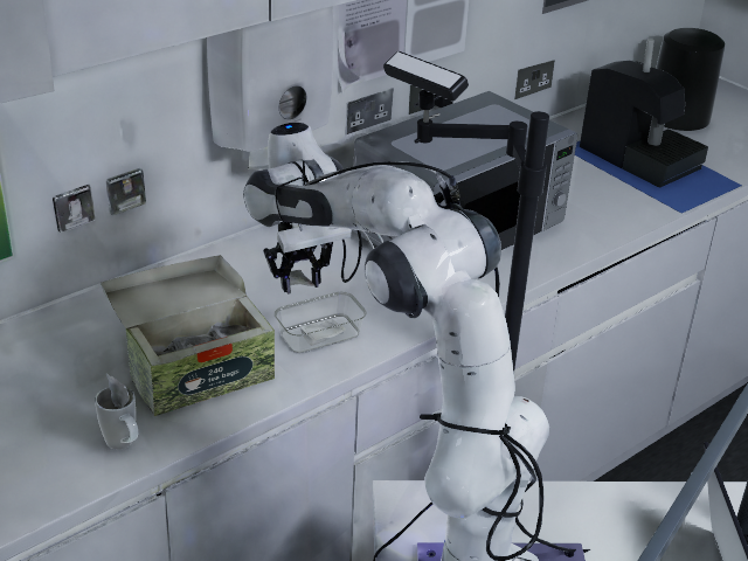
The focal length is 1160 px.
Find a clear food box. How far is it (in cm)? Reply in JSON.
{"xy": [326, 306], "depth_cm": 243.6}
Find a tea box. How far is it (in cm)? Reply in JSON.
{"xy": [154, 309], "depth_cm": 224.9}
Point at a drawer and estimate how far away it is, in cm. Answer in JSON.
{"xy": [628, 283], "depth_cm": 284.9}
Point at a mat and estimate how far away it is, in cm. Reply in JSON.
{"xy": [680, 201], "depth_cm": 292.8}
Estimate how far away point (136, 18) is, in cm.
194.0
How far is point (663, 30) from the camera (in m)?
3.466
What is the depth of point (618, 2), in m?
3.260
